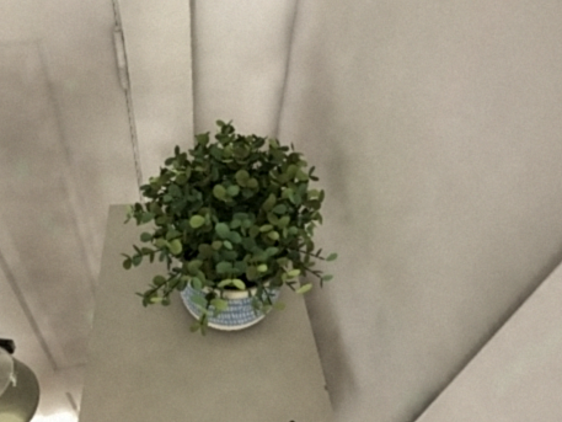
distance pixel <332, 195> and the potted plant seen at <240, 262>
0.209 metres
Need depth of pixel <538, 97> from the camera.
0.259 metres
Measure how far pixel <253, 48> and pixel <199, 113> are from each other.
0.173 metres
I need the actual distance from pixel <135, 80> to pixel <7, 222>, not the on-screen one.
0.463 metres
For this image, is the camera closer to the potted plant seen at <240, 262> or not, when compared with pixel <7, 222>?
yep
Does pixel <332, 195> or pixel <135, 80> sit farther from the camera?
pixel <135, 80>
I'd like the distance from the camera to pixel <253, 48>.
0.747 metres
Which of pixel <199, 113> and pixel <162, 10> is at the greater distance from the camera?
pixel <199, 113>
